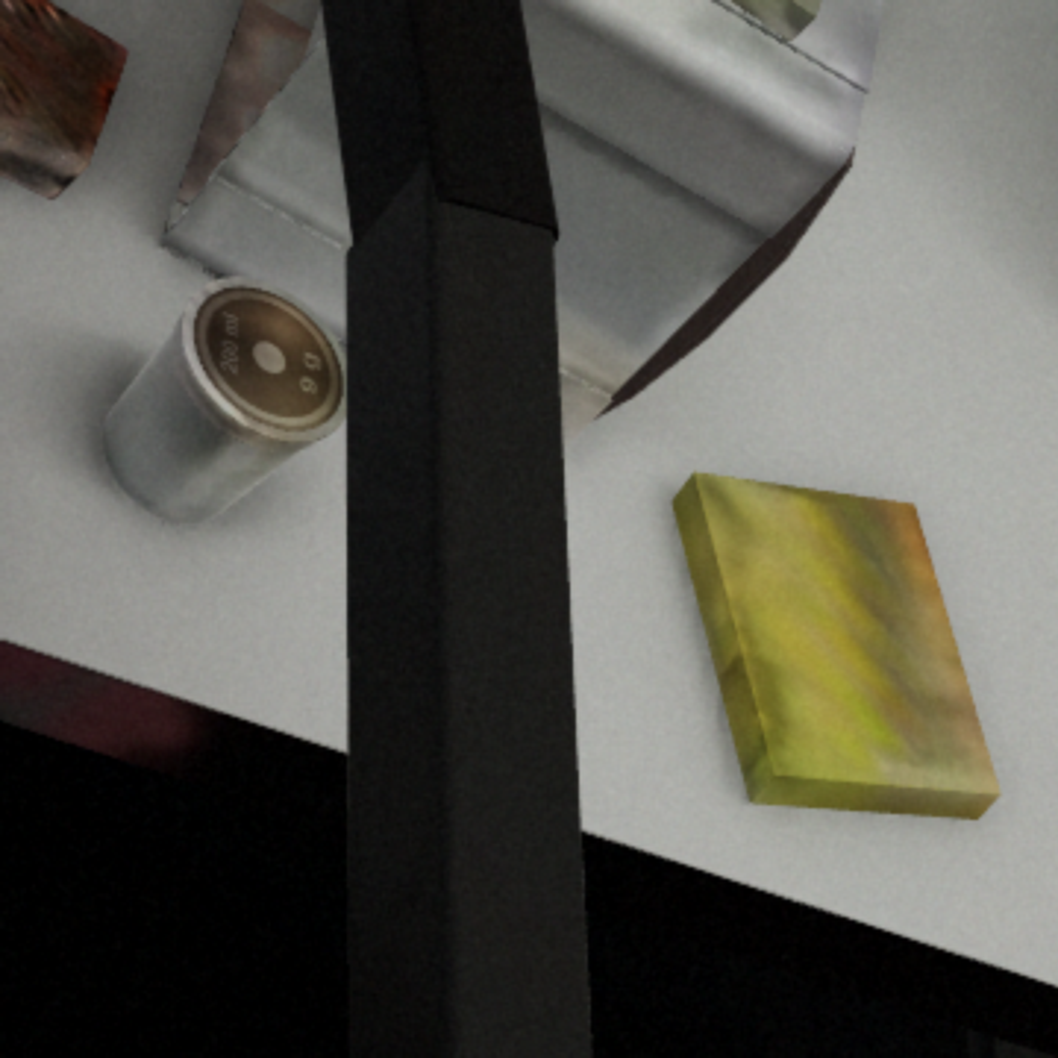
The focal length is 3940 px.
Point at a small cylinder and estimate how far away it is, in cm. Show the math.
Location: (239, 404)
Endpoints: (129, 497), (313, 313)
Apparent size = sqrt((313 - 129)**2 + (497 - 313)**2) = 260 px
Actual size ~ 6.1 cm
Distance = focal length * actual size / apparent size = 3940 * 6.1 / 260 = 92.4 cm
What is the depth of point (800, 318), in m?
1.11
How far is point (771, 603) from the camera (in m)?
1.02
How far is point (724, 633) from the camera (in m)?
1.01
